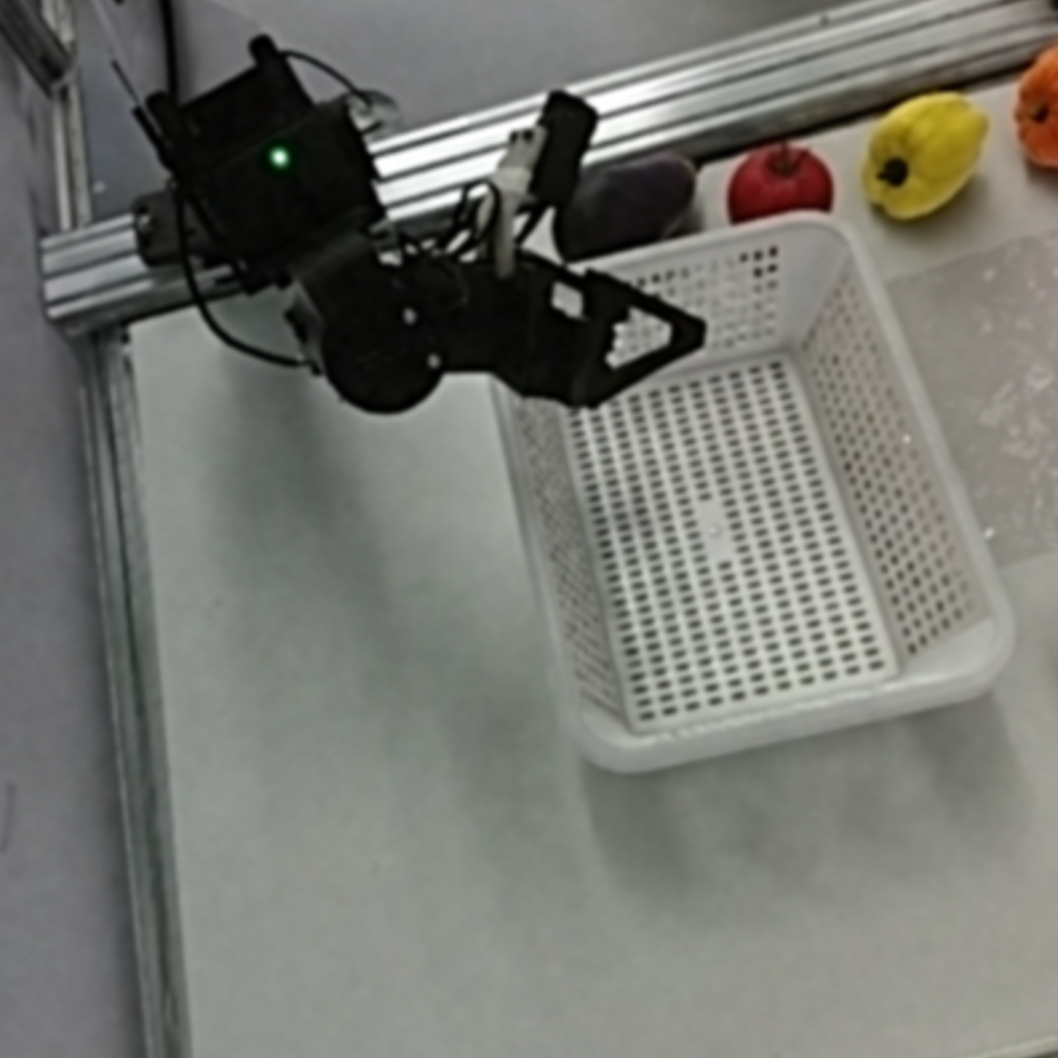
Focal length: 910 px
From this photo, how wide is the white plastic basket located at (816, 257)? Use a full sentence. The real-world width of the white plastic basket located at (816, 257) is close to 26.4 cm.
Depth estimate for the yellow bell pepper located at (947, 140), please. Use a full sentence. From the viewpoint of this photo, the yellow bell pepper located at (947, 140) is 66.7 cm away.
